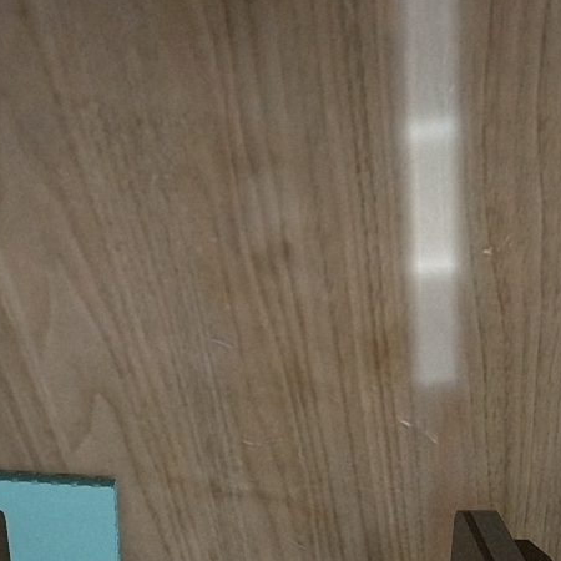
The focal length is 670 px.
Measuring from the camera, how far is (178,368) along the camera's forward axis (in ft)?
1.01

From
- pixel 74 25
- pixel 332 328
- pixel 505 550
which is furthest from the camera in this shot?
pixel 332 328

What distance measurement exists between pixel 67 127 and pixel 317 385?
6.14 inches

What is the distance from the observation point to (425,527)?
35.5cm

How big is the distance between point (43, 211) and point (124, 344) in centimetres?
6.9

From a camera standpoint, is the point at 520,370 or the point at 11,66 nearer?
the point at 11,66

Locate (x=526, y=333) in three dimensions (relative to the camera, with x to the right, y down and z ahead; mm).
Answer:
(109, 23, 300)

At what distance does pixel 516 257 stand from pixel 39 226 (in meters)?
0.20

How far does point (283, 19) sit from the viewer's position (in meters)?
0.24

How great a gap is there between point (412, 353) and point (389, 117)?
0.353 feet

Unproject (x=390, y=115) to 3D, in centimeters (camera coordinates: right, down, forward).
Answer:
(4.1, -6.2, 25.5)

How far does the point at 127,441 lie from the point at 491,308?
0.600 ft

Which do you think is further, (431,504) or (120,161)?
(431,504)

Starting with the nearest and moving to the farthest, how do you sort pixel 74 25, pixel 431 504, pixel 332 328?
pixel 74 25 < pixel 332 328 < pixel 431 504

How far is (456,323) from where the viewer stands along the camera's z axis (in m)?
0.30

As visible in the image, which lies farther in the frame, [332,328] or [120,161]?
[332,328]

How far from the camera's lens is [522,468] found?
0.34m

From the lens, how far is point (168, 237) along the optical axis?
278 millimetres

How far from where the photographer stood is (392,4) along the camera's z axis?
23.8 cm

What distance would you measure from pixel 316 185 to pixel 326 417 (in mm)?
116

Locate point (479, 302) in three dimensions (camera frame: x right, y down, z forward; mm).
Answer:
(86, 9, 292)

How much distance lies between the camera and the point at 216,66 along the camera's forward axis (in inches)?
9.73

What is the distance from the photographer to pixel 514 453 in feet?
1.09
